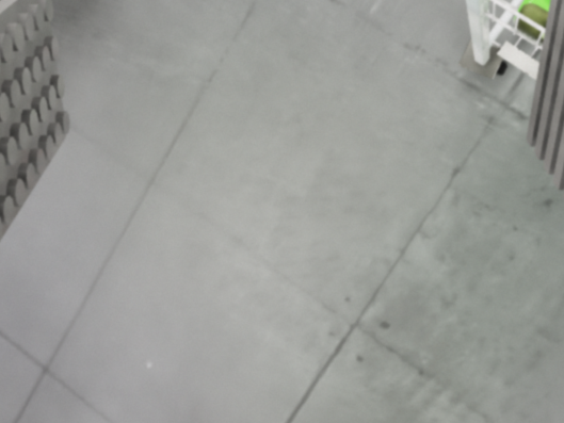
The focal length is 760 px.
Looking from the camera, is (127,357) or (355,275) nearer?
(355,275)

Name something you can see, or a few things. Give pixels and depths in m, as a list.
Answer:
- snack rack [488,59]: 1.038 m

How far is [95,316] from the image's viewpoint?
1274 mm

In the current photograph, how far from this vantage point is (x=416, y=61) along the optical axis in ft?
3.655

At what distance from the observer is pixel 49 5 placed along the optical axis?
9.5 cm

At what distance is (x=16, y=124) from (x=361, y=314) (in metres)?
1.095

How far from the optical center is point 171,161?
1.222 metres

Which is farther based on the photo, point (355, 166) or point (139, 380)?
point (139, 380)

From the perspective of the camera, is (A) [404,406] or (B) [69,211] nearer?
(A) [404,406]

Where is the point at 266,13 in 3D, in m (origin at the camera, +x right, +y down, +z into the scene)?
(-0.025, -0.304, 1.167)

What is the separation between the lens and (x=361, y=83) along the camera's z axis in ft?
3.728

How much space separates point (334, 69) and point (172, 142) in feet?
0.933

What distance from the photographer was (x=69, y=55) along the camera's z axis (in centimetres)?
125.7

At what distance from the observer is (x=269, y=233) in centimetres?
118.7

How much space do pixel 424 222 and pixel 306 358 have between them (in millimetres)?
280

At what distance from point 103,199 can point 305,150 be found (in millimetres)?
352

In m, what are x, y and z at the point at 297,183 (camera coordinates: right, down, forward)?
(0.025, -0.043, 1.171)

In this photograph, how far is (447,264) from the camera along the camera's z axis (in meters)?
1.120
